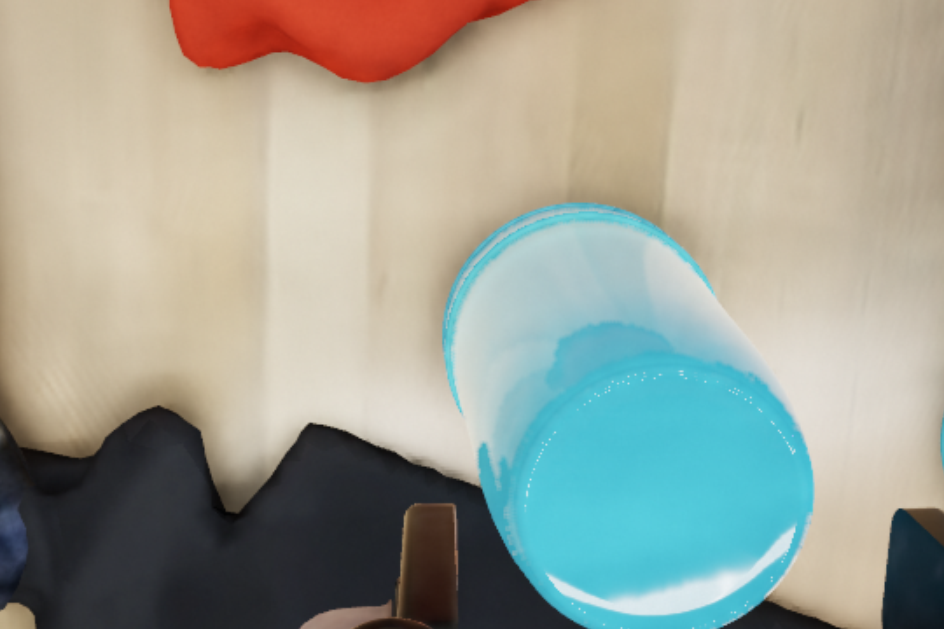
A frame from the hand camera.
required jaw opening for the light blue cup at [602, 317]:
5.4 centimetres.
